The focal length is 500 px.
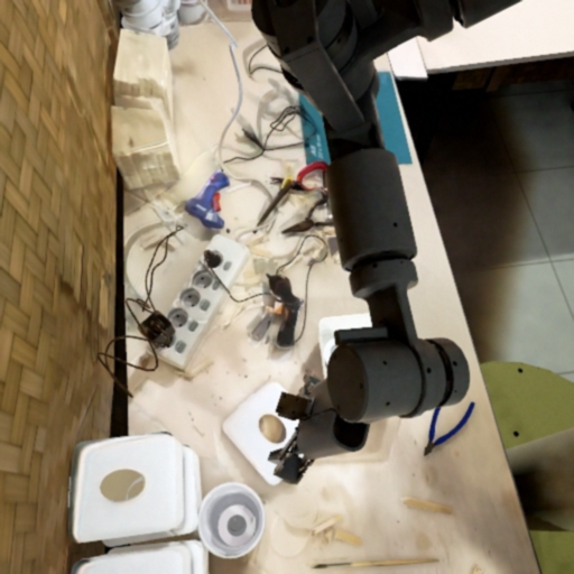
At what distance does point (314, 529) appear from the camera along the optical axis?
29.81 inches

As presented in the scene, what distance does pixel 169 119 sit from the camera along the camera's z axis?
1.061 meters

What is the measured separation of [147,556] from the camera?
598 mm

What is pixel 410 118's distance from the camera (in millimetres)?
2087

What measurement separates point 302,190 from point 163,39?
1.508 ft

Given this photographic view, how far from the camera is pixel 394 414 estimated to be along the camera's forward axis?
1.252 feet

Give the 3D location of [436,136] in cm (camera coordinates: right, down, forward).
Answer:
(61.2, -61.7, 204.6)

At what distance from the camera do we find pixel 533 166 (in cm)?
198.2

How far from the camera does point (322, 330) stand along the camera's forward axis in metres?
0.866

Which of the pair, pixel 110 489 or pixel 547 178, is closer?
pixel 110 489

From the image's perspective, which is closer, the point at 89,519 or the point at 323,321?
the point at 89,519

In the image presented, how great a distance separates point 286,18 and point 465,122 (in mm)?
1935

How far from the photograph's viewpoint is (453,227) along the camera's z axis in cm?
186.1

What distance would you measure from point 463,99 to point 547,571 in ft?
5.819

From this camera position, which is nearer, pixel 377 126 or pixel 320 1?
pixel 320 1

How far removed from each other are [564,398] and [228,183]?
96.6cm

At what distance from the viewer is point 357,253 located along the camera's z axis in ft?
1.343

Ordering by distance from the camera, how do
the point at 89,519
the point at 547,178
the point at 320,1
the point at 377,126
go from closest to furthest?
the point at 320,1
the point at 377,126
the point at 89,519
the point at 547,178

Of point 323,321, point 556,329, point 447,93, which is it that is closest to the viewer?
point 323,321

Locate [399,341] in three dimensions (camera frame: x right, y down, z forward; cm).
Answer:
(9.0, 4.3, 40.0)

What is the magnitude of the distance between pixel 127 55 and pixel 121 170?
0.828 ft

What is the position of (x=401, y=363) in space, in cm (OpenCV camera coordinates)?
(8.6, 5.8, 37.5)

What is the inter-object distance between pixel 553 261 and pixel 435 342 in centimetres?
162.8
